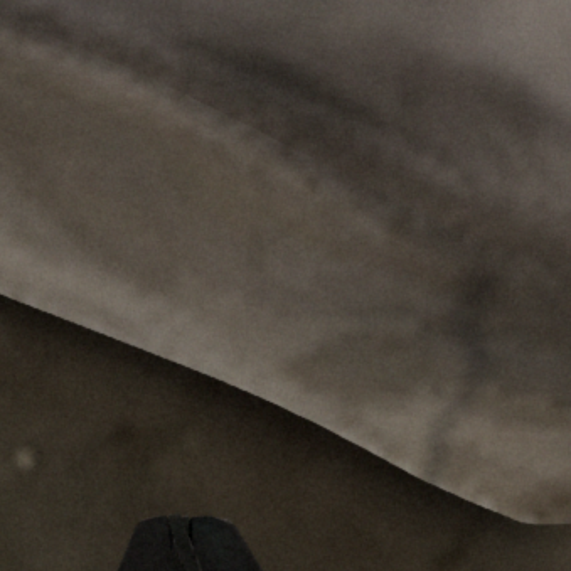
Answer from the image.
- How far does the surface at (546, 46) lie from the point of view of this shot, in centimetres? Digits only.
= 6.7
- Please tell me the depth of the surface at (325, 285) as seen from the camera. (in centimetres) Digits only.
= 8.4
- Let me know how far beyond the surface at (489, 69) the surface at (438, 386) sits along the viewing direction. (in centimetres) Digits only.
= 3.0
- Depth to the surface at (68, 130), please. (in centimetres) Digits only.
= 8.0
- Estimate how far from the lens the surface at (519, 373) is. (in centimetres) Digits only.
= 8.5
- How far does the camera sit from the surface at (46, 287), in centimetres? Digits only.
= 12.7
